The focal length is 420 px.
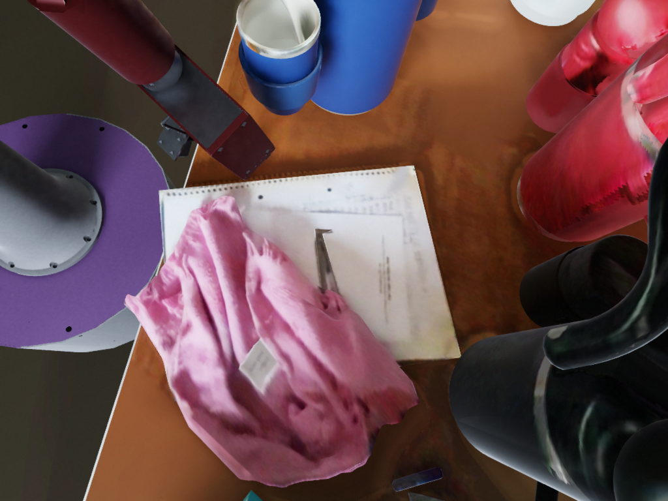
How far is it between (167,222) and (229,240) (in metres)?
0.08

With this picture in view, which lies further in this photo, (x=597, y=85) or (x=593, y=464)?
(x=597, y=85)

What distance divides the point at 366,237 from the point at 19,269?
835 mm

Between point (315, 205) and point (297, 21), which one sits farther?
point (315, 205)

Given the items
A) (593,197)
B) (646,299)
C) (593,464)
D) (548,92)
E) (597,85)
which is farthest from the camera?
(548,92)

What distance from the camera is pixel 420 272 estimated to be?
466mm

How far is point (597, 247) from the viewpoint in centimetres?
34.2

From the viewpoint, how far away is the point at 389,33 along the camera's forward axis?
39.2cm

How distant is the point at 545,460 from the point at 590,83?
0.36 m

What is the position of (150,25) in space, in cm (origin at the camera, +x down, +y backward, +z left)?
(-14.6, -27.0, 11.9)

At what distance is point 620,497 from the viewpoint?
0.20 m

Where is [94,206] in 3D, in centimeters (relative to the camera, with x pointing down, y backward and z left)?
(-10.0, -94.5, 54.3)

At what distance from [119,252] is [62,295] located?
0.14 metres

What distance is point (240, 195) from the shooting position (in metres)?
0.47

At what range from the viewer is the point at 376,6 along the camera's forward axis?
356 millimetres

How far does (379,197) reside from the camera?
0.49 metres

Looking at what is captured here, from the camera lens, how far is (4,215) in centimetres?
73.3
